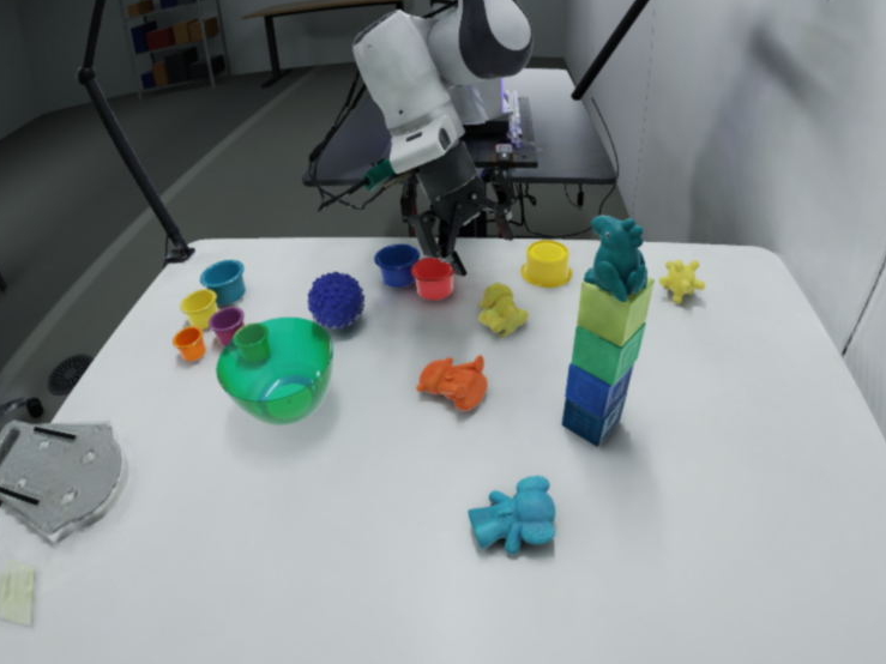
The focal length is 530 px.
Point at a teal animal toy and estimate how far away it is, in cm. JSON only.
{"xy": [618, 258], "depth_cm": 46.7}
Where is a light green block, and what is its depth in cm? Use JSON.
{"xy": [595, 305], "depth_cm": 50.5}
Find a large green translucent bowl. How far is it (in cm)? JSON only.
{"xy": [269, 378], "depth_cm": 68.9}
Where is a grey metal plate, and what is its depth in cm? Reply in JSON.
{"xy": [46, 490], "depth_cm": 50.6}
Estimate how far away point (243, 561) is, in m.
0.48
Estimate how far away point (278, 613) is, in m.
0.44
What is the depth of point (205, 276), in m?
0.84
